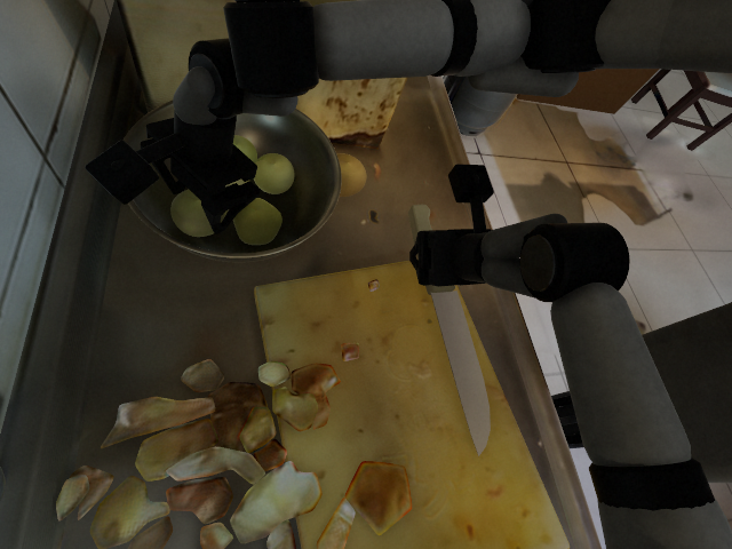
In this picture, how far from the camera is the kitchen knife seen at 466,349 in millimeters? 495
How long would a straight line from the kitchen knife seen at 466,349 to the yellow cutting board seen at 381,404 be in millimeters? 135
quick q: the yellow cutting board seen at 381,404 under 740 mm from the cam? Answer yes or no. yes
